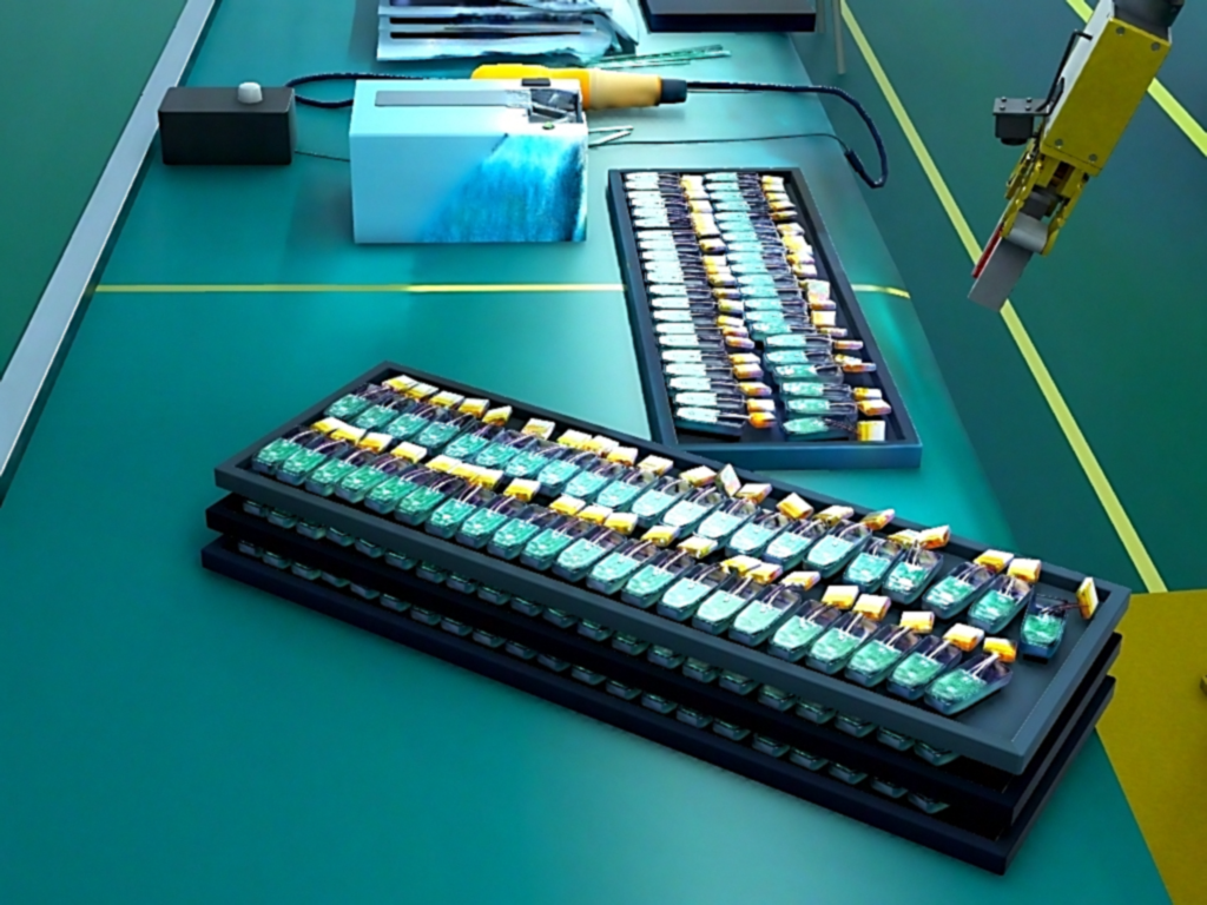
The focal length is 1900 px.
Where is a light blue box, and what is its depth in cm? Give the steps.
Location: (404, 171)
Endpoints: (350, 161), (588, 159)
Apparent span = sqrt((588 - 350)^2 + (161 - 159)^2) = 238 px
Real span: about 18.3 cm
Depth = focal length * real span / apparent span = 1900 * 18.3 / 238 = 146.1 cm
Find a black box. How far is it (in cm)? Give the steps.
Location: (246, 119)
Endpoints: (159, 123), (296, 123)
Apparent span = 296 - 159 = 137 px
Real span: about 11.7 cm
Depth = focal length * real span / apparent span = 1900 * 11.7 / 137 = 162.3 cm
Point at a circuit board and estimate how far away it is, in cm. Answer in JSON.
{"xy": [696, 416], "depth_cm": 121.4}
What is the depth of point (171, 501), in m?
1.147
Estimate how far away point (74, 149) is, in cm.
165.1
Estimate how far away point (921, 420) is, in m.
1.256
